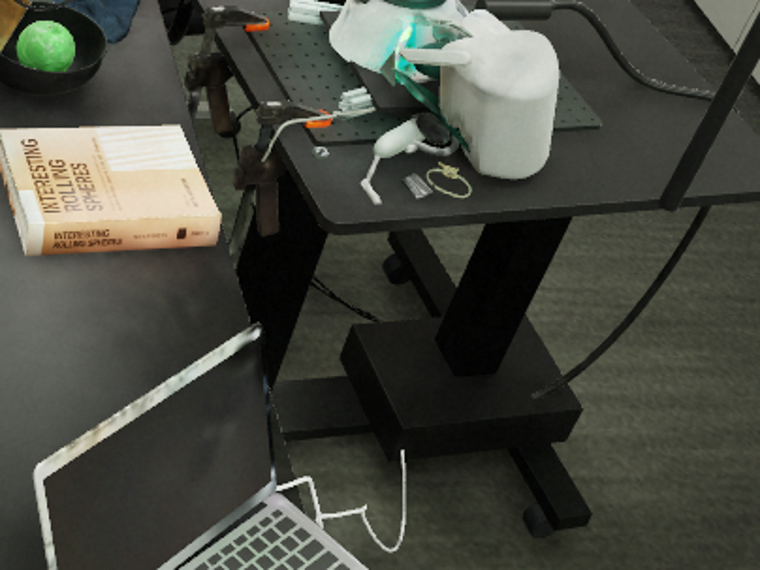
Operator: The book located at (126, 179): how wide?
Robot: 0.25 metres
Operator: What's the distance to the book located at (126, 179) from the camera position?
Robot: 1.83 metres
